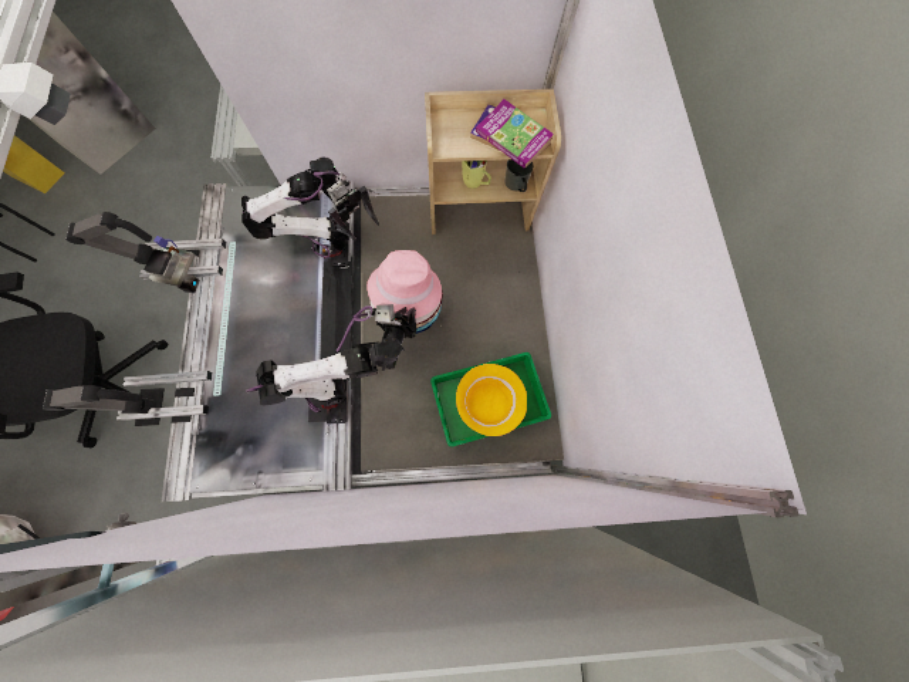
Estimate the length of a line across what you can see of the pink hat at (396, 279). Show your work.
Real size: about 22.8 cm
Endpoints: (372, 274), (441, 290)
Apparent size = sqrt((441 - 372)^2 + (290 - 274)^2) = 71 px
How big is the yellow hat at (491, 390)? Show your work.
Real size: about 24.4 cm
Endpoints: (491, 363), (491, 436)
Apparent size = 436 - 363 = 73 px
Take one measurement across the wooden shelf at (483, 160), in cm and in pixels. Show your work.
Real size: about 40.6 cm
Endpoints: (427, 162), (556, 158)
Apparent size = sqrt((556 - 427)^2 + (162 - 158)^2) = 129 px
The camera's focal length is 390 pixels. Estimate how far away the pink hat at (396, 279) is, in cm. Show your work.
Depth = focal length * real size / apparent size = 390 * 22.8 / 71 = 125.2 cm
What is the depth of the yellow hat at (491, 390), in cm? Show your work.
Depth = focal length * real size / apparent size = 390 * 24.4 / 73 = 130.4 cm
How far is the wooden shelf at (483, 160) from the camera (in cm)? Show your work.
Depth = focal length * real size / apparent size = 390 * 40.6 / 129 = 122.7 cm
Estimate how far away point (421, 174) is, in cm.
166.8
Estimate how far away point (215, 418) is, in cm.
138.4
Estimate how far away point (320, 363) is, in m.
1.022
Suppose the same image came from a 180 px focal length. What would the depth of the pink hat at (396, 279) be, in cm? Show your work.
Depth = focal length * real size / apparent size = 180 * 22.8 / 71 = 57.8 cm
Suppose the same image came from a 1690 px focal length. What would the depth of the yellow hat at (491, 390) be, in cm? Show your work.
Depth = focal length * real size / apparent size = 1690 * 24.4 / 73 = 564.9 cm
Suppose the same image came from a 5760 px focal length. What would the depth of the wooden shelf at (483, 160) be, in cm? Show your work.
Depth = focal length * real size / apparent size = 5760 * 40.6 / 129 = 1812.8 cm
